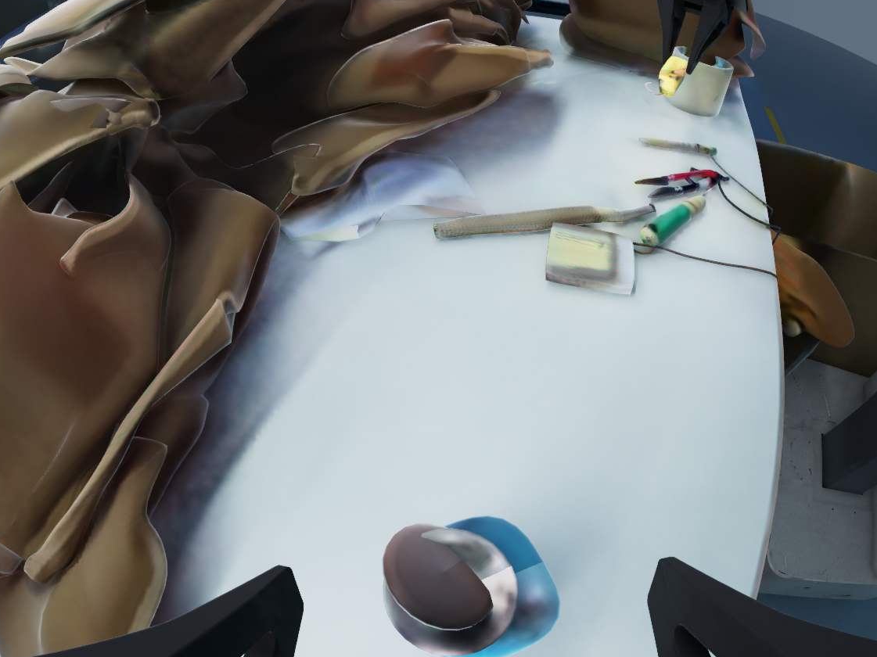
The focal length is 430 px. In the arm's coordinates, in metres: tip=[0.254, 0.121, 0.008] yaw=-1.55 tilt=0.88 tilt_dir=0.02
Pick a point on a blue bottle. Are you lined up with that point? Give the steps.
Blue bottle: pixel (491, 604)
Going straight down, the gripper lands at: (475, 598)
Offset right in the picture ≈ 0.005 m
Offset up in the picture ≈ -0.002 m
Picture right, in the arm's axes = (cos(yaw), sin(yaw)) = (cos(-1.55), sin(-1.55)) = (0.021, -1.000)
Picture up, in the arm's axes = (-sin(yaw), cos(yaw)) = (1.000, 0.021)
Move = offset right × picture right + offset up × picture up = 0.005 × (0.021, -1.000) + (-0.002) × (1.000, 0.021) = (-0.002, -0.005) m
Goal = tip + move = (0.254, 0.121) + (-0.002, -0.005) = (0.252, 0.116) m
Length of the move = √((-0.002)² + (-0.005)²) = 0.005 m
Lined up (within 0.02 m)? 0.005 < 0.02, so yes
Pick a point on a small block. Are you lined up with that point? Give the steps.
Small block: pixel (586, 248)
Going straight down, the gripper lands at: (475, 598)
Offset right in the picture ≈ 0.083 m
Offset up in the picture ≈ 0.240 m
Picture right, in the arm's axes = (cos(yaw), sin(yaw)) = (cos(-1.55), sin(-1.55)) = (0.021, -1.000)
Picture up, in the arm's axes = (-sin(yaw), cos(yaw)) = (1.000, 0.021)
Move = offset right × picture right + offset up × picture up = 0.083 × (0.021, -1.000) + 0.240 × (1.000, 0.021) = (0.242, -0.078) m
Goal = tip + move = (0.254, 0.121) + (0.242, -0.078) = (0.496, 0.043) m
Length of the move = √(0.242² + (-0.078)²) = 0.254 m
Lined up (within 0.02 m)? 0.254 ≥ 0.02, so no
